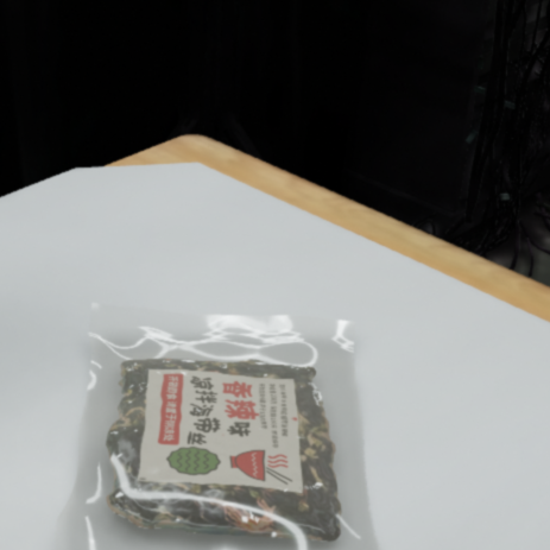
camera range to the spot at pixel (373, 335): 0.92 m
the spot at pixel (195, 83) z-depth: 2.14 m
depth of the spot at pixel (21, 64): 2.21 m
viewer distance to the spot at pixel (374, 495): 0.76 m
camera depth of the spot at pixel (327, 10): 2.28 m
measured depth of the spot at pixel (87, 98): 2.39 m
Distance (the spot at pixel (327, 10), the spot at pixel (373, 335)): 1.47 m
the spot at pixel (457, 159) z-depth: 2.24 m
